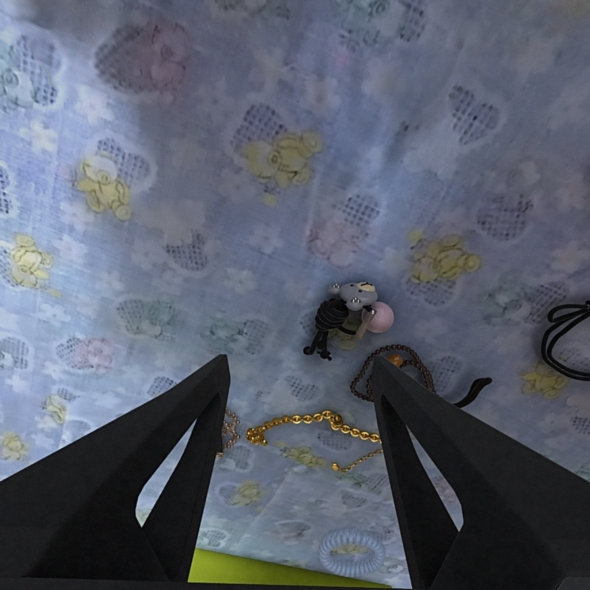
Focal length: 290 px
What's the straight distance from the rose gold hair clip at <231, 431> over to pixel <514, 66>? Use mm. Reply in plain English.

I get 234 mm.

Looking at this photo, would you say the blue spiral hair tie at <324, 552> is nearer to the camera than the brown bead jewelry at <422, 369>? (yes/no)

No.

In terms of distance to the camera, which is greater: the black cord hair tie at <556, 337> or the gold chain bracelet at <268, 425>? Reply in plain English.

The more distant is the gold chain bracelet.

